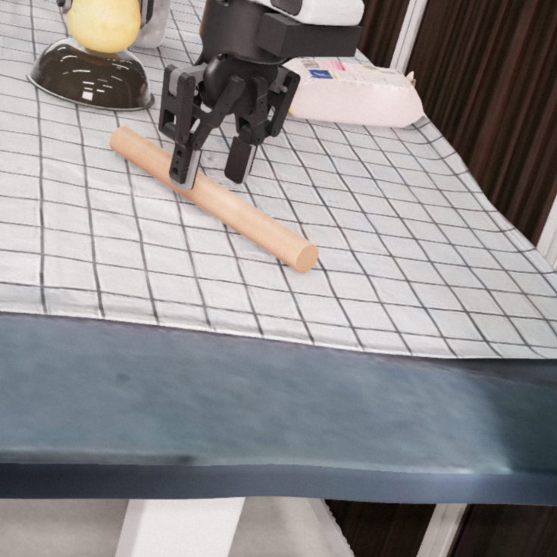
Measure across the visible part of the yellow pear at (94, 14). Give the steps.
True size: about 7.2 cm
Opposite edges: (66, 14), (140, 14)
Size in the image = 140 - 66 = 74 px
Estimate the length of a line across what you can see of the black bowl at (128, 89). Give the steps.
True size: about 11.6 cm
Opposite edges: (34, 61), (149, 88)
Size in the image = sqrt((149 - 34)^2 + (88 - 61)^2) = 118 px
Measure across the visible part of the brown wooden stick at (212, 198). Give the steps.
True size: about 2.6 cm
Opposite edges: (205, 211), (221, 186)
Size in the image = sqrt((221 - 205)^2 + (211 - 186)^2) = 30 px
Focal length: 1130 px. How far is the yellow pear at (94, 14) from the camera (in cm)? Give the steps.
Depth = focal length * true size / size in the image = 1130 * 7.2 / 74 = 109.9 cm
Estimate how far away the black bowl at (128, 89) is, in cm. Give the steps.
Depth = focal length * true size / size in the image = 1130 * 11.6 / 118 = 111.1 cm
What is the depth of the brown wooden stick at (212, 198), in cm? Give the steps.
Depth = focal length * true size / size in the image = 1130 * 2.6 / 30 = 97.9 cm
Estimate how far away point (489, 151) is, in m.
1.41
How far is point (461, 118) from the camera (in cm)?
148.0
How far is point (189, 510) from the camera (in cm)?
89.4
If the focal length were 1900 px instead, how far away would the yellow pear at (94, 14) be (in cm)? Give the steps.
Depth = focal length * true size / size in the image = 1900 * 7.2 / 74 = 184.9 cm
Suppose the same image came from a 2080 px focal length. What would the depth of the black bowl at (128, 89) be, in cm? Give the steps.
Depth = focal length * true size / size in the image = 2080 * 11.6 / 118 = 204.5 cm
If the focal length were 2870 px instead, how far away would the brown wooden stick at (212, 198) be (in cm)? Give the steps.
Depth = focal length * true size / size in the image = 2870 * 2.6 / 30 = 248.7 cm
